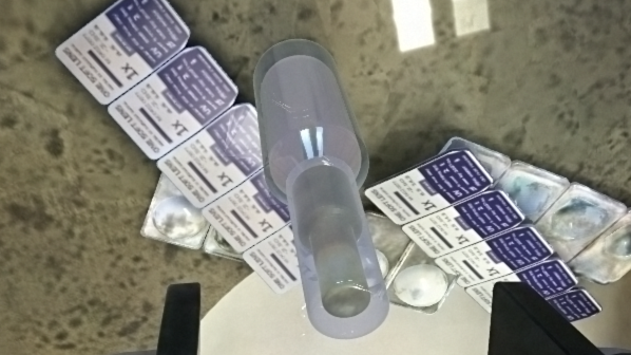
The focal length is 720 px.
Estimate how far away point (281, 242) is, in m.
0.311
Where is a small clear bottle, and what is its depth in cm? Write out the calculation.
Pixel: (308, 91)
Edges: (258, 128), (352, 108)
Size in the image = √((352 - 258)² + (128 - 108)²) = 96 px
Real size ≈ 3.2 cm
Distance = focal length · real size / size in the image = 720 · 3.2 / 96 = 24.0 cm
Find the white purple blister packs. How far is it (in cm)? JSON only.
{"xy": [484, 250], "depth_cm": 31.8}
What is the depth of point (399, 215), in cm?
30.4
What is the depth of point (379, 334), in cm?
56.0
